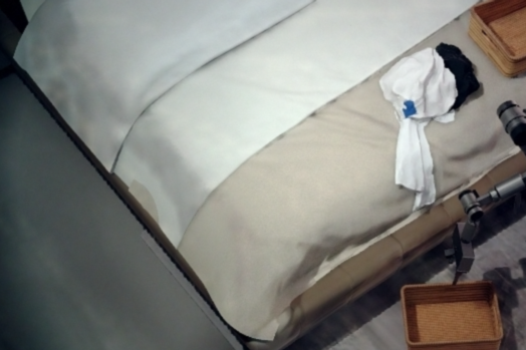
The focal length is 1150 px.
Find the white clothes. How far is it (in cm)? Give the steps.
Pixel: (415, 81)
Edge pixels: (395, 107), (449, 70)
Span in the image = sqrt((449 - 395)**2 + (107 - 70)**2) = 65 px
True span ~ 23.6 cm
Distance = focal length * true span / span in the image = 1150 * 23.6 / 65 = 417.5 cm
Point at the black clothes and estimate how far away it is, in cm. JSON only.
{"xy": [457, 68], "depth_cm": 424.6}
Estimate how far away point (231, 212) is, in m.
3.982
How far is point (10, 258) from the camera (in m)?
4.449
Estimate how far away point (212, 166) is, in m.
4.078
